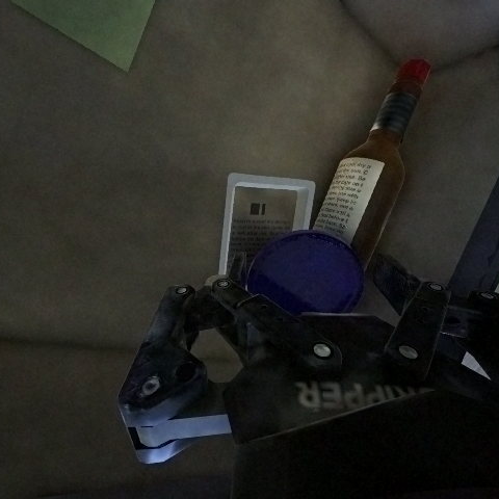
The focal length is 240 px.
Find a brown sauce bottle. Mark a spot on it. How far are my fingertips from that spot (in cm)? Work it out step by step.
Where the fingertips would meet: at (308, 256), depth ≈ 17.1 cm
Brown sauce bottle: at (379, 173), depth ≈ 17.0 cm
Ahead = object depth - fingertip depth = 17.0 - 17.1 = -0.1 cm
Right of the fingertips ≈ 5.2 cm
Down from the fingertips ≈ -5.9 cm
Total distance = √(ahead² + right² + down²) = √((-0.1)² + 5.2² + (-5.9)²) = 7.9 cm
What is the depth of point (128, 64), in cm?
13.7
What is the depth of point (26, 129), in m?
0.128
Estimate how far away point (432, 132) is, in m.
0.191
